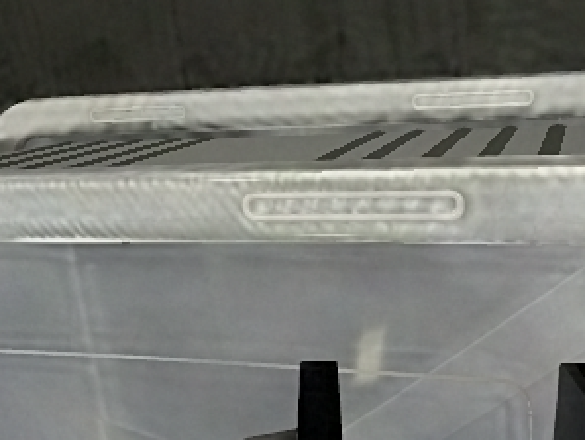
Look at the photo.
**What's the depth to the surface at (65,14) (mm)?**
1043 mm

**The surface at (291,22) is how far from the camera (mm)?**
949 mm

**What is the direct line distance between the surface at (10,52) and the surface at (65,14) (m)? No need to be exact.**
0.10 m

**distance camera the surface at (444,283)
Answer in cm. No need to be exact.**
32 cm

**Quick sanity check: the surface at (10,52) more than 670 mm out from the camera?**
yes

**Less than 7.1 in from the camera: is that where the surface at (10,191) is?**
no

